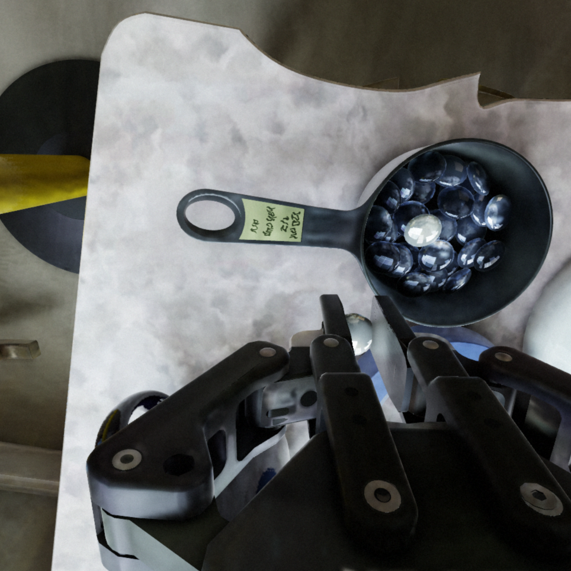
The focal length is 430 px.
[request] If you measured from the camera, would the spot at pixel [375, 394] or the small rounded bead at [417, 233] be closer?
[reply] the spot at pixel [375, 394]
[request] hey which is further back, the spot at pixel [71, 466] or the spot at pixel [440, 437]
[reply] the spot at pixel [71, 466]
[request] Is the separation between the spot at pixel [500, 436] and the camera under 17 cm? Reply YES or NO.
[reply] YES
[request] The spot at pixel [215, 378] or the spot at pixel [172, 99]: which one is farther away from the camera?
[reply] the spot at pixel [172, 99]
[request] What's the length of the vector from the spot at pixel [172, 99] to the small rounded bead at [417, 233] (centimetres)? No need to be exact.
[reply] around 13 cm
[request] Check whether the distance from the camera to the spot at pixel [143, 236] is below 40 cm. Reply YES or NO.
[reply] YES
